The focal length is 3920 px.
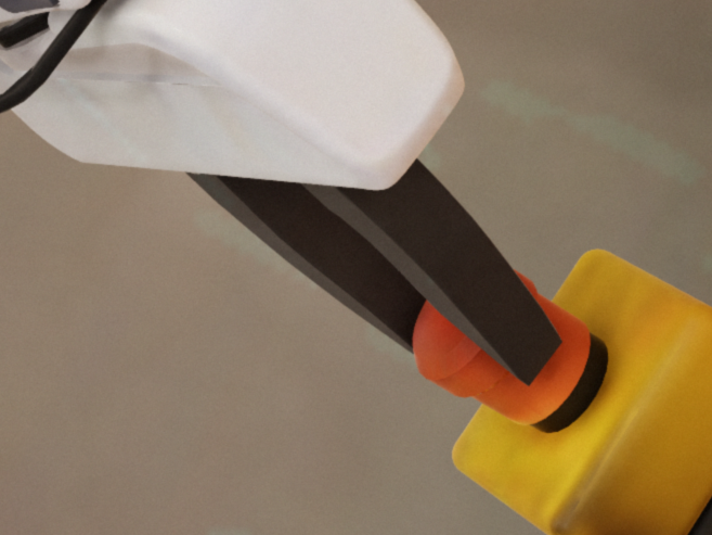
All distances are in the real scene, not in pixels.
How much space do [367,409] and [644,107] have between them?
0.17 metres

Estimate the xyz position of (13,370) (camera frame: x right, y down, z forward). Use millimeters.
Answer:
(-130, 39, 1482)

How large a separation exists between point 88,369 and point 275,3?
0.61 metres

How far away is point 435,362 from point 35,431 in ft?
1.66

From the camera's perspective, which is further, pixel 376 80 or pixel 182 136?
pixel 182 136

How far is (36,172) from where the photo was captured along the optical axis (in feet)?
4.69

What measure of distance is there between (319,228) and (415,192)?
0.224 feet

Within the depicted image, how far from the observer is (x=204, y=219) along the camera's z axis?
4.755ft

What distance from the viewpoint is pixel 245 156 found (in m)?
0.95

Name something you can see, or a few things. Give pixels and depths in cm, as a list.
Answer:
- emergency stop button (636, 417): 101.1 cm

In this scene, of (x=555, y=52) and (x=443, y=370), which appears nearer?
(x=443, y=370)

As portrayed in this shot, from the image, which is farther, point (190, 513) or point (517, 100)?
point (190, 513)

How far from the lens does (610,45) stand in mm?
1420

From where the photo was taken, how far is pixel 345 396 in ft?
4.93

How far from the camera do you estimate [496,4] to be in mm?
1406

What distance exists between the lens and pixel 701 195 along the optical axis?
1463mm

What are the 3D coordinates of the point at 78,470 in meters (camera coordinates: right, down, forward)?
(-0.107, 0.078, 1.512)

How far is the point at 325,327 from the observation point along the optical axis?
1483 mm
